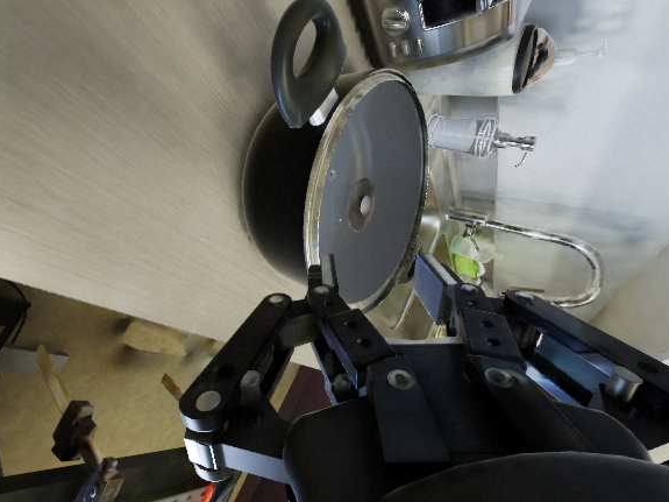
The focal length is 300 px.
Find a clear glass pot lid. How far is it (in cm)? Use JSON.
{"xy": [361, 204], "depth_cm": 32.3}
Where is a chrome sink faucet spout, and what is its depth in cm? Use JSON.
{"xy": [593, 254], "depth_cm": 70.3}
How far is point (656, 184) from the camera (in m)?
0.656
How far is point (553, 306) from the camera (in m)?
0.112
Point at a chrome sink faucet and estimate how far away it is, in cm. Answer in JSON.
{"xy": [471, 224], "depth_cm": 87.8}
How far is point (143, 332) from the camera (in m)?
1.258
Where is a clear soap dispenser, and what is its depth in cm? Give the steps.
Pixel: (486, 139)
Opposite edges: (463, 152), (465, 119)
Apparent size = sqrt((465 - 463)**2 + (152 - 119)**2) = 33 px
Physical size ~ 6.4 cm
Depth = focal length * physical size / apparent size = 300 * 6.4 / 33 = 58.2 cm
